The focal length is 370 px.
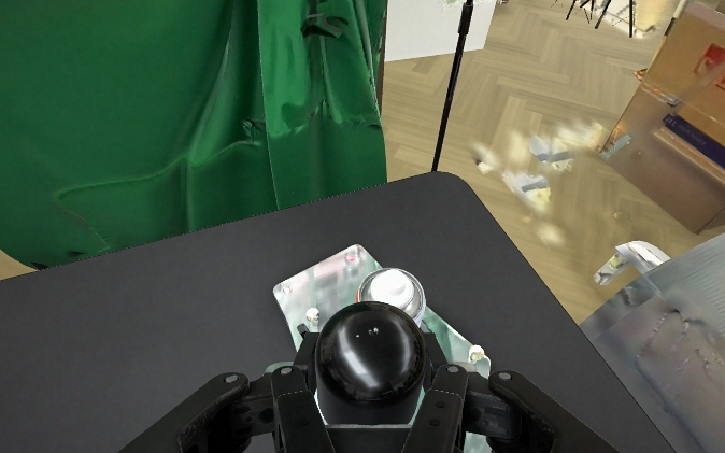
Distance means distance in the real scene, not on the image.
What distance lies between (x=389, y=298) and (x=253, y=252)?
293 millimetres

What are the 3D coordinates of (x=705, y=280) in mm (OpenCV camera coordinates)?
(500, 79, 520)

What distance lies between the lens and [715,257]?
511 mm

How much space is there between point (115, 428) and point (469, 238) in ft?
1.497

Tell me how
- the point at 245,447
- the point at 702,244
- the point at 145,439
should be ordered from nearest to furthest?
the point at 145,439 < the point at 245,447 < the point at 702,244

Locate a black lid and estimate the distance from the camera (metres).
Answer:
(374, 337), 0.157 metres

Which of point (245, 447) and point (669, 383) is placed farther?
point (669, 383)

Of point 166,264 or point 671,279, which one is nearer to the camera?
point 166,264

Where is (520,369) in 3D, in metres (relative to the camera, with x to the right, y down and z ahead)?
(0.175, 0.159, 0.400)

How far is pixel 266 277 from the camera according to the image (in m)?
0.474

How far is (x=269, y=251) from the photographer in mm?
500

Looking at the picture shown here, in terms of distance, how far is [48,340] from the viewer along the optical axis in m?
0.420

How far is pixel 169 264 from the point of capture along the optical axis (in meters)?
0.486

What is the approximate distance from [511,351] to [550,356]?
0.044m

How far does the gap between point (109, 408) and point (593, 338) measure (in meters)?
0.755

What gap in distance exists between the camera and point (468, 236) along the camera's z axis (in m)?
0.520

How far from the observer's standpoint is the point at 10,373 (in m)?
0.397

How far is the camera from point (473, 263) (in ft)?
1.609
